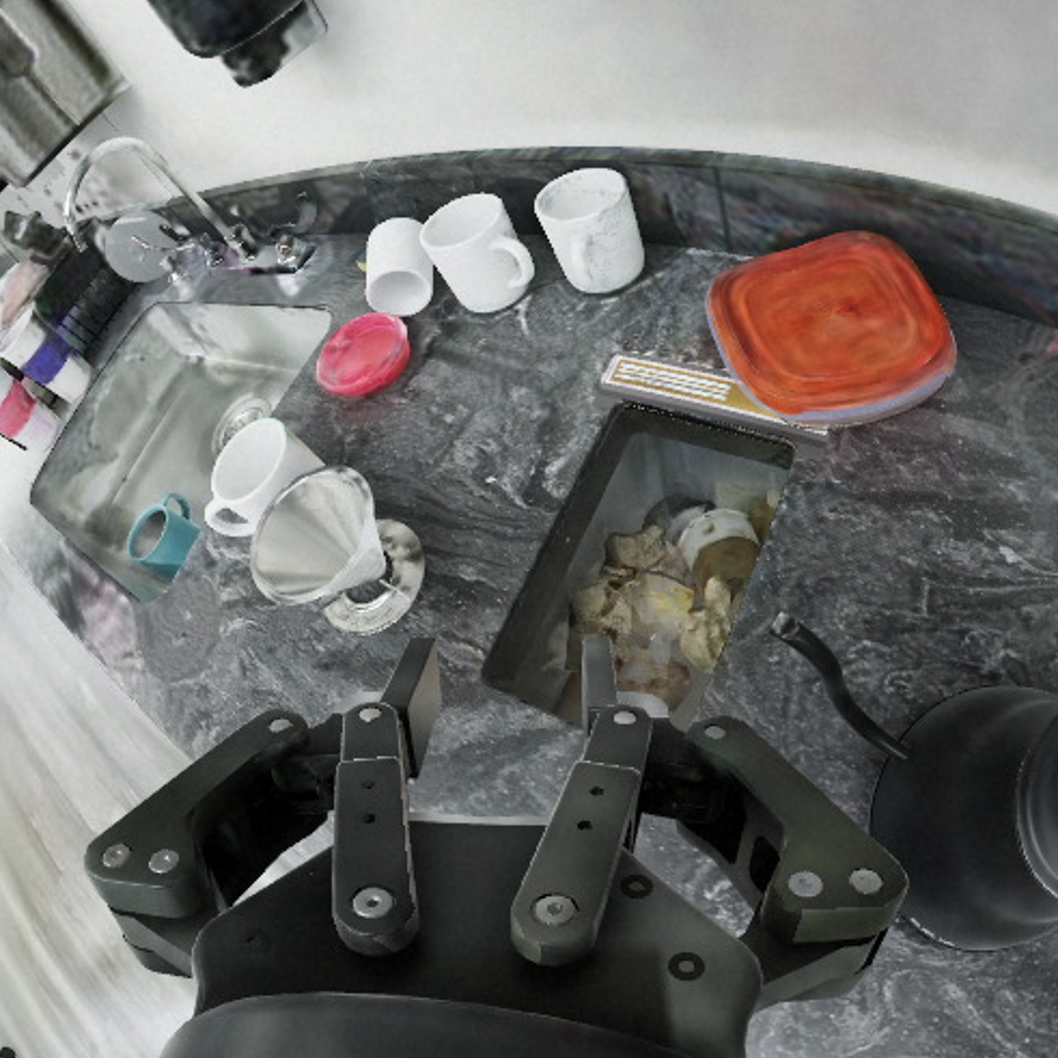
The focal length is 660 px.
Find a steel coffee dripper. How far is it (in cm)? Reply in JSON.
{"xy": [315, 554], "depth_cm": 47.9}
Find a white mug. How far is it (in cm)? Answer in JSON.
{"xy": [248, 477], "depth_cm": 52.4}
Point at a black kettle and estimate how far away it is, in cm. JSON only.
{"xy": [923, 785], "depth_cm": 26.4}
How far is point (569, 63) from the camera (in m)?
0.429
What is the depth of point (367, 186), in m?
0.647
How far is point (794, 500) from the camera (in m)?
0.422
